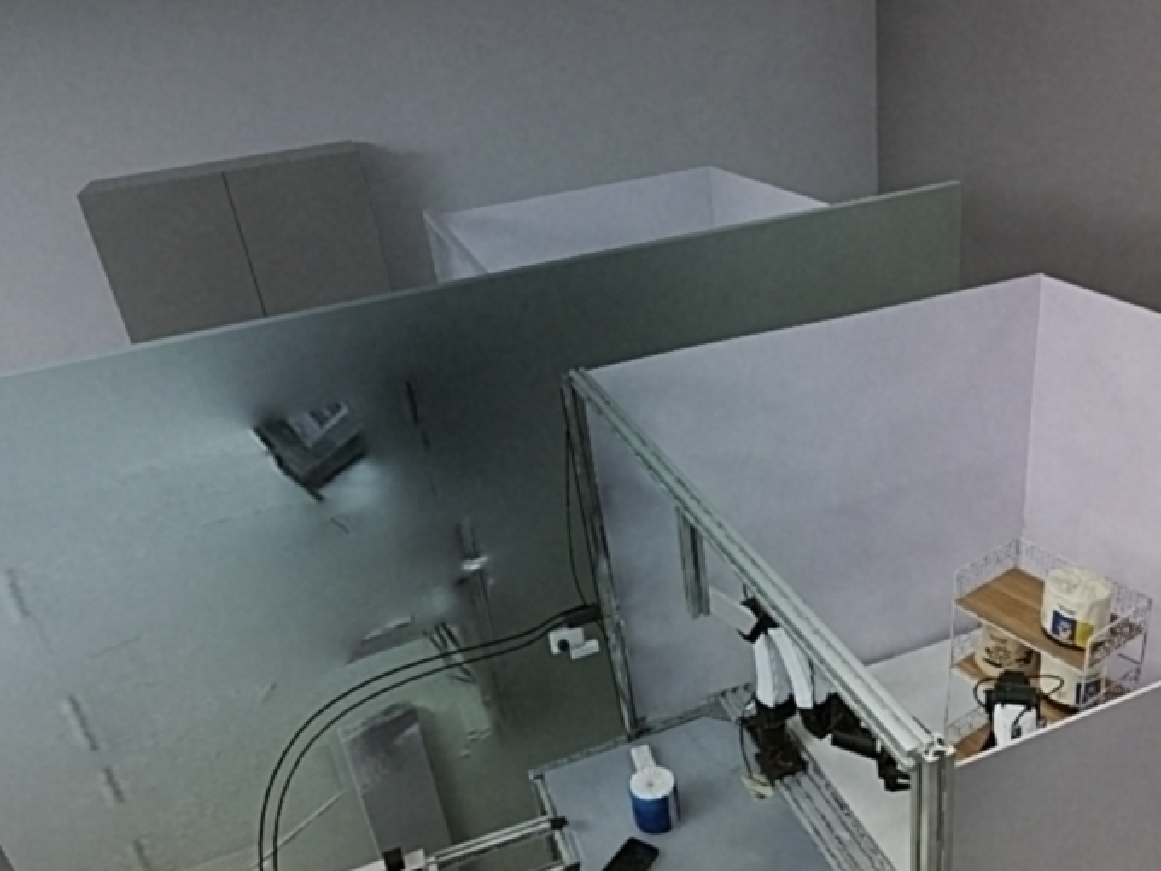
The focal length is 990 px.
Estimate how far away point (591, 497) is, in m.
2.05
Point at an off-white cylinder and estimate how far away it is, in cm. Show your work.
Pixel: (1073, 607)
Edge pixels: (1069, 648), (1083, 567)
Apparent size = sqrt((1083 - 1069)**2 + (648 - 567)**2) = 82 px
Physical size ~ 15.6 cm
Depth = focal length * physical size / apparent size = 990 * 15.6 / 82 = 188.3 cm
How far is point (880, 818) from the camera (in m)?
2.06
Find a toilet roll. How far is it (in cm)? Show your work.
Pixel: (651, 781)
Edge pixels: (648, 765), (660, 835)
Apparent size = sqrt((660 - 648)**2 + (835 - 765)**2) = 71 px
Physical size ~ 14.4 cm
Depth = focal length * physical size / apparent size = 990 * 14.4 / 71 = 200.8 cm
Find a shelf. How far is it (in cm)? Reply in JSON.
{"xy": [1016, 588], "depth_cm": 202.5}
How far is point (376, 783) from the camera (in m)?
2.61
